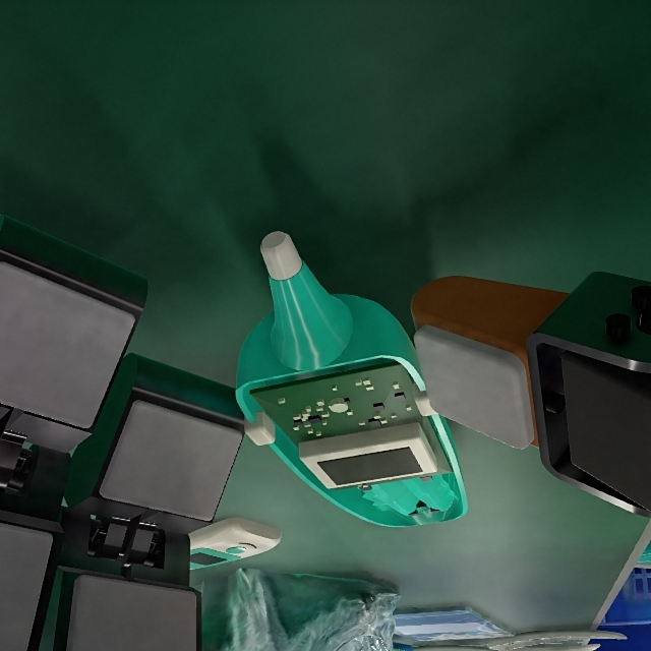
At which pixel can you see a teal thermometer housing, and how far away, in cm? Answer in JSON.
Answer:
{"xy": [354, 403], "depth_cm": 15.6}

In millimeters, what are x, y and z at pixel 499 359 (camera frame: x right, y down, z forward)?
(31, 6, 123)

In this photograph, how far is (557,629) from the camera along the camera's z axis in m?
0.654

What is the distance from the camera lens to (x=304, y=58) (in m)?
0.119

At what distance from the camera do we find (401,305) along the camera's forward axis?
0.607ft

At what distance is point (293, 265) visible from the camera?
0.435ft

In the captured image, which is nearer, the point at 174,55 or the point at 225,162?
the point at 174,55

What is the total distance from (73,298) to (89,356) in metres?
0.011

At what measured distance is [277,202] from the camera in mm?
151

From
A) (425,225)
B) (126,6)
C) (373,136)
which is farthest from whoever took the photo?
(425,225)

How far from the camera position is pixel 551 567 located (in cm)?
43.9

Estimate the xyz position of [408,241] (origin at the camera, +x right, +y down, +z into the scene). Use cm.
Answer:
(1.9, -1.9, 16.2)

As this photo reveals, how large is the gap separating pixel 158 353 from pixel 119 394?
0.060 meters

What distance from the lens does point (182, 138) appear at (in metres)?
0.135

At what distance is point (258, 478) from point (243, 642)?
0.168m

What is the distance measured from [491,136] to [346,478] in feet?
0.301

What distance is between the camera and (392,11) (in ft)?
0.367

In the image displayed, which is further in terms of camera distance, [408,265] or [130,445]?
[408,265]
